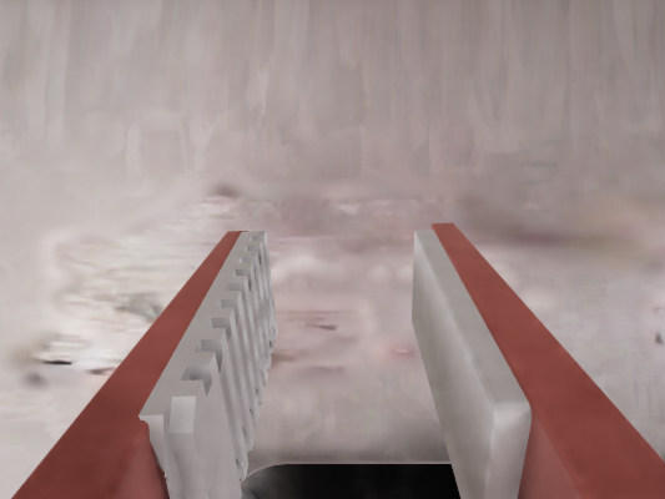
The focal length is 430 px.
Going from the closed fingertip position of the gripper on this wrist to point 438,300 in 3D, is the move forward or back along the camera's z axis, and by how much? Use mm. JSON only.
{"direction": "back", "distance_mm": 21}

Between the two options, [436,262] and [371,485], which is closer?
[436,262]

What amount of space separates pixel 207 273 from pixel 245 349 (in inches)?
0.46

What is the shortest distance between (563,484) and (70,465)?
3.5 cm

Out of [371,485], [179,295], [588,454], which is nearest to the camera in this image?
[588,454]

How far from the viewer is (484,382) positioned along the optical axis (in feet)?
0.123

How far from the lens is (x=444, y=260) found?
6.0 cm

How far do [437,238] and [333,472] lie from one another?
18.21 inches

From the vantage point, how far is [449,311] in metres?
0.048

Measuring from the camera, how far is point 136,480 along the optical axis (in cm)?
3.2

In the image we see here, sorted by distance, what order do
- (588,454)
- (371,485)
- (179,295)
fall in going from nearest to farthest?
(588,454) → (179,295) → (371,485)

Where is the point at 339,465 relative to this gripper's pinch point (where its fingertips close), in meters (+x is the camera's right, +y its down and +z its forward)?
(0.007, 0.227, 0.387)

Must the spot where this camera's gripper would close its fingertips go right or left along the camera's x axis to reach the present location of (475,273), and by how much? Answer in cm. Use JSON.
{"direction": "right", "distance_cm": 1.7}

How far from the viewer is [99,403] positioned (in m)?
0.037

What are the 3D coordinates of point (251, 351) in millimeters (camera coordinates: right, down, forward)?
(-11, 14, 59)

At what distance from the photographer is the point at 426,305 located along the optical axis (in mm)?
63

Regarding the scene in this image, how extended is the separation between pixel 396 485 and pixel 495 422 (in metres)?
0.490

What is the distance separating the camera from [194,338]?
0.044 metres

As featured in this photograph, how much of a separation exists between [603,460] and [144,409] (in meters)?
0.034

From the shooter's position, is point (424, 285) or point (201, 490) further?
point (424, 285)

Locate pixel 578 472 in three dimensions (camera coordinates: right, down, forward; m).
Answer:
(0.016, 0.015, 0.028)

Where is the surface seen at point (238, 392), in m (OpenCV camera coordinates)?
(-0.011, 0.017, 0.051)

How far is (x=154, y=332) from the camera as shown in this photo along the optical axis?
46mm

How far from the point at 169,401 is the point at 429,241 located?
0.143 feet

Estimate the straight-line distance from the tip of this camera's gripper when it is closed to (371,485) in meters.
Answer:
0.458

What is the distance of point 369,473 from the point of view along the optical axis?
461 mm

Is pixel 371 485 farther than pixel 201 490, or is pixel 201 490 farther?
pixel 371 485
